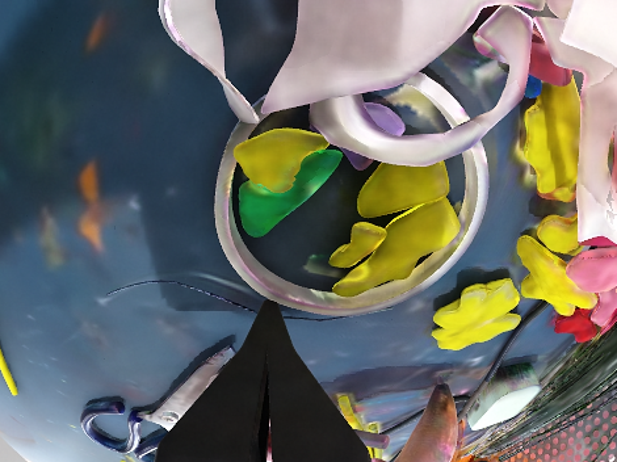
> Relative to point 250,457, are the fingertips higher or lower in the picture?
higher
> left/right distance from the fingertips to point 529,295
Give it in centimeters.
right: 12.9 centimeters
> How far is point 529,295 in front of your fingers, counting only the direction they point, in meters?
0.005 meters
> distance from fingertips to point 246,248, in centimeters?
2.8 centimeters
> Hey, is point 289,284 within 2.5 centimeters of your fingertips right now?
yes
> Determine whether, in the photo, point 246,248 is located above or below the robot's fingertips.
above
